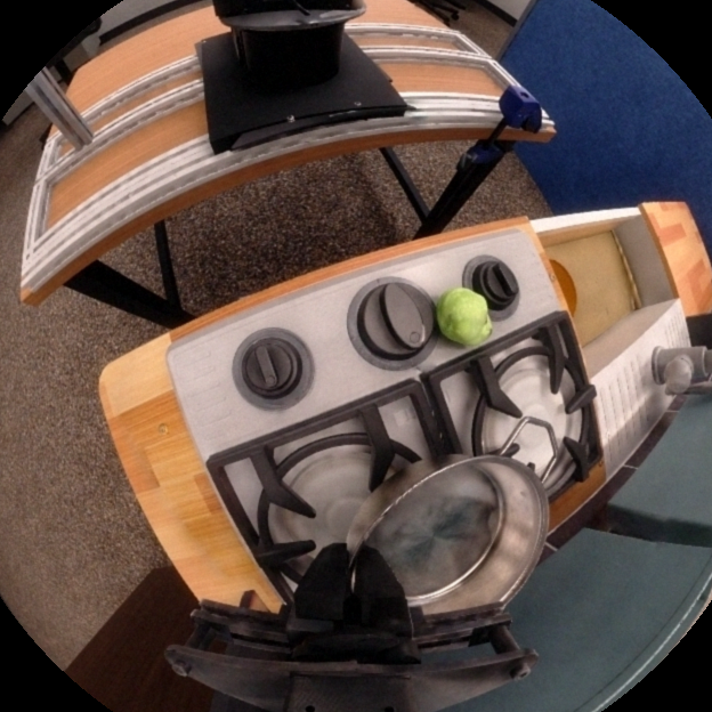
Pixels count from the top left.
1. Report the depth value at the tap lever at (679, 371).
0.175 m
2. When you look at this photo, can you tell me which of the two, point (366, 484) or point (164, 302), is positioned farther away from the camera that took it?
Point (164, 302)
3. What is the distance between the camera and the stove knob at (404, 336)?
0.157 m
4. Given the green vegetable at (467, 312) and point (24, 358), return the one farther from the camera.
Point (24, 358)
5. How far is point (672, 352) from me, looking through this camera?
0.203 m
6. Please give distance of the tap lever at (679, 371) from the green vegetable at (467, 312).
0.283 m
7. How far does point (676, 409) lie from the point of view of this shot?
0.213 m
